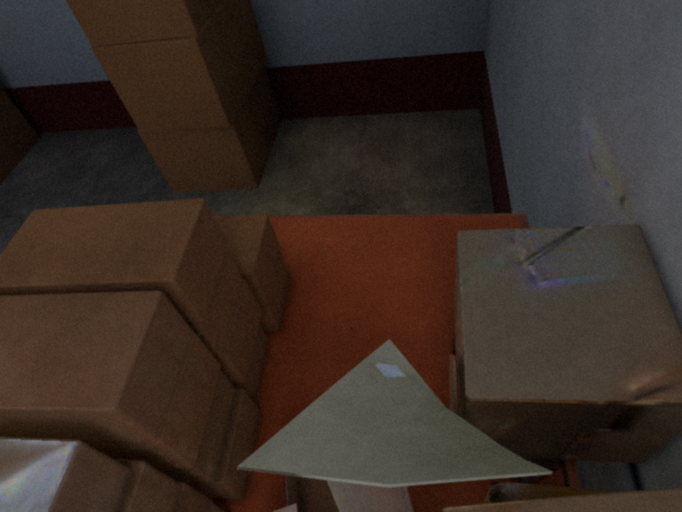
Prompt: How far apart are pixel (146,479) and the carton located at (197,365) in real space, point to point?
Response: ~109 millimeters

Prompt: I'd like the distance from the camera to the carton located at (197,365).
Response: ~455 millimeters

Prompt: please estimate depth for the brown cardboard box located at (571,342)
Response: ~436 millimeters

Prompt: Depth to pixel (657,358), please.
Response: ~413 millimeters

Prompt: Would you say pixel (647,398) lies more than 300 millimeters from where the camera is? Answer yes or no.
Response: yes

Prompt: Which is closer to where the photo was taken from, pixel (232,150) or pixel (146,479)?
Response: pixel (146,479)

